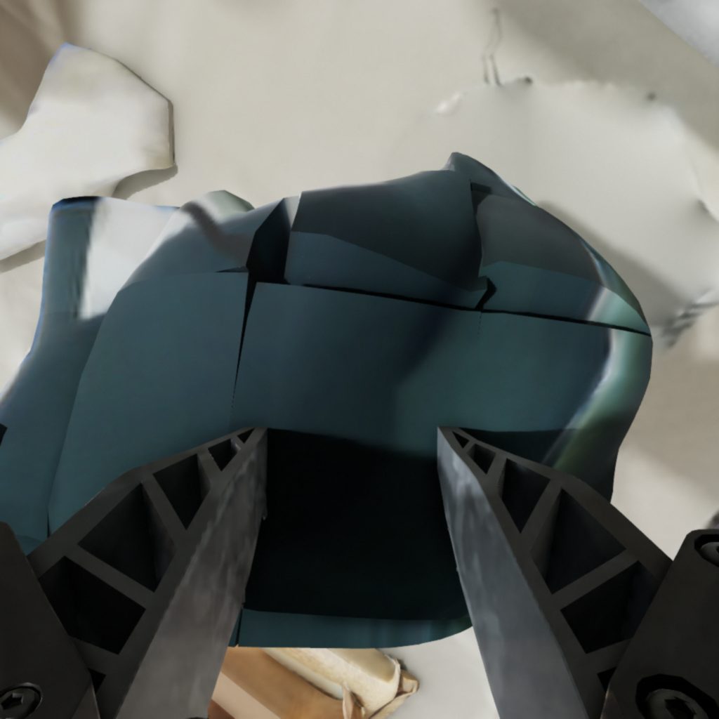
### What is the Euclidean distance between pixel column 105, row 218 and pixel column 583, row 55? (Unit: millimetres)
267

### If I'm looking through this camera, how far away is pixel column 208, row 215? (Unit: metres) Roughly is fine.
0.14

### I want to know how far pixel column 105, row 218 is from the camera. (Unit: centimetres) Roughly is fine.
18

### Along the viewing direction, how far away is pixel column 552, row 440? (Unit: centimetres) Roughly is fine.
12

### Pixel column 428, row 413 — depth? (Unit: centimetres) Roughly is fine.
11

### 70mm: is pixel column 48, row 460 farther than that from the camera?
yes

